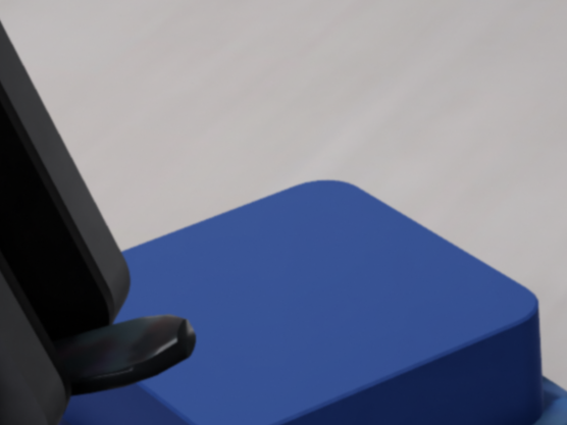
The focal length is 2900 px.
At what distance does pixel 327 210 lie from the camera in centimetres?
43.3

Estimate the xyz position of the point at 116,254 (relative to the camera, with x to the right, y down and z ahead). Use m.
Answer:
(-0.014, 0.004, 0.252)

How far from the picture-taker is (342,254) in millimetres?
421

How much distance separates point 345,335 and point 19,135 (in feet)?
0.534

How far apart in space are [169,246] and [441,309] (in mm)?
46

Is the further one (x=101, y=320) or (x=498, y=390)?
(x=498, y=390)

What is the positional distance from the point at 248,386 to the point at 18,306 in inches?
6.23

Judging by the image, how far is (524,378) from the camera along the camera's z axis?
40.4cm

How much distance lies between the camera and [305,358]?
1.297ft

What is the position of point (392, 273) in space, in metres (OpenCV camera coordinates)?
(0.015, 0.009, 0.414)

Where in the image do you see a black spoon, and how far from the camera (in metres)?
[107,365], 0.240 metres

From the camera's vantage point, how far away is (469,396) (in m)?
0.399

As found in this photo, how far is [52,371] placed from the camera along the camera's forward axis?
23.5 centimetres

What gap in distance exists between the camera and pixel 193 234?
43.0 cm

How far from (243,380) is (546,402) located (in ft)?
0.158

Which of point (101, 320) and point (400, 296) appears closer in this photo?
point (101, 320)

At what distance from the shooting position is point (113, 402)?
40.3 centimetres

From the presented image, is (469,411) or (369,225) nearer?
(469,411)
